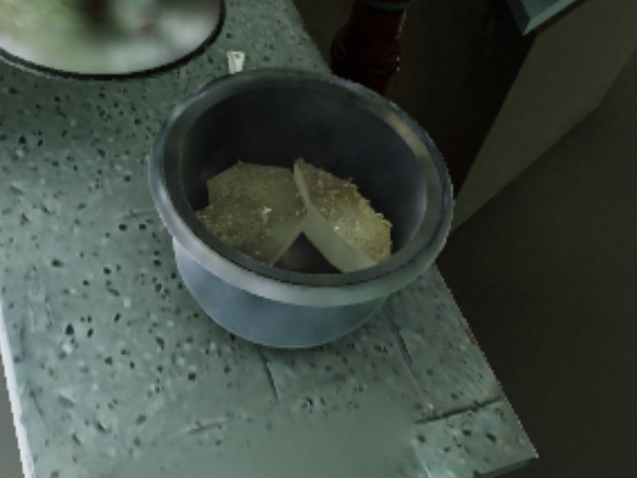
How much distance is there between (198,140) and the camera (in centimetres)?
82.5

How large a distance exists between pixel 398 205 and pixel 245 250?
184 mm

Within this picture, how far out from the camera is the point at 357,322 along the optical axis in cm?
80.6

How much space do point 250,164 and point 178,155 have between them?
0.530 feet

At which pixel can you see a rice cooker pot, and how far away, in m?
[303, 122], 0.896 m

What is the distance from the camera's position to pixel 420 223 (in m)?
0.774

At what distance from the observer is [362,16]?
1458mm

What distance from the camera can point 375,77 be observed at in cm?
152.8

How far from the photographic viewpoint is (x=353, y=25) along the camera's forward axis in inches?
58.61

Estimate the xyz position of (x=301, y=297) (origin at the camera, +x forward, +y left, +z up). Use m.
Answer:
(0.682, 0.015, -0.052)

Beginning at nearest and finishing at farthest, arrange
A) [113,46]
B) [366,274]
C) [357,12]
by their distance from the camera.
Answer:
[366,274]
[113,46]
[357,12]

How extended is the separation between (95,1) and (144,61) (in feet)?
0.273

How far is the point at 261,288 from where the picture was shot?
2.229ft

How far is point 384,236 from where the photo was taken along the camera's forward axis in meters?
0.864

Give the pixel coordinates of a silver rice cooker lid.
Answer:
(144, 30)

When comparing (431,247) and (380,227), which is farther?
(380,227)

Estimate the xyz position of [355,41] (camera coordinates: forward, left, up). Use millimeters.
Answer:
(1502, -72, 384)

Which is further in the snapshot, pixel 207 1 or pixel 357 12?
pixel 357 12

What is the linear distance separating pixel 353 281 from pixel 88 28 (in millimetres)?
374
